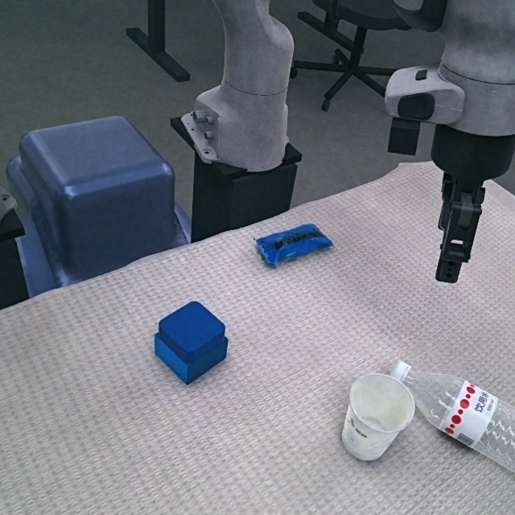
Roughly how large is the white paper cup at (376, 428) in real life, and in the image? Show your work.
Real size ≈ 9.6 cm
Edges: (371, 460), (386, 375)
Size in the image = √((386 - 371)² + (460 - 375)²) = 86 px
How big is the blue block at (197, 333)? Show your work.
Real size ≈ 8.4 cm
Edges: (166, 365), (215, 316)
Size in the image = √((215 - 166)² + (365 - 316)²) = 69 px
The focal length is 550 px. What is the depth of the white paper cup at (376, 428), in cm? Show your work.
Depth = focal length · real size / size in the image = 550 · 9.6 / 86 = 61.4 cm
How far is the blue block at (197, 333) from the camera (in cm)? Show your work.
Depth = focal length · real size / size in the image = 550 · 8.4 / 69 = 67.0 cm
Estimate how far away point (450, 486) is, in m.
0.612
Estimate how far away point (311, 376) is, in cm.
68.9
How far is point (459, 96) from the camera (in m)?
0.460
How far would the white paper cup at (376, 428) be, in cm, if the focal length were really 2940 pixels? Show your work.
Depth = focal length · real size / size in the image = 2940 · 9.6 / 86 = 328.2 cm
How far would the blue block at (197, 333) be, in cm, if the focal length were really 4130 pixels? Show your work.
Depth = focal length · real size / size in the image = 4130 · 8.4 / 69 = 502.8 cm
